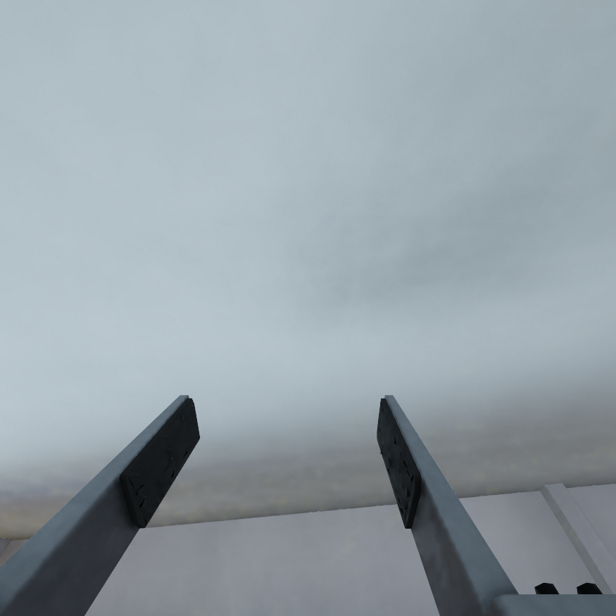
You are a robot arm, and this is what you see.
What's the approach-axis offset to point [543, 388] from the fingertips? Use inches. 6.1 inches
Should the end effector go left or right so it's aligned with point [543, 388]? right
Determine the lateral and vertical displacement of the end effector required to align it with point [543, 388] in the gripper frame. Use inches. 11.0 inches to the right and 3.0 inches down
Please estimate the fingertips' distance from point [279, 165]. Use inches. 5.5 inches
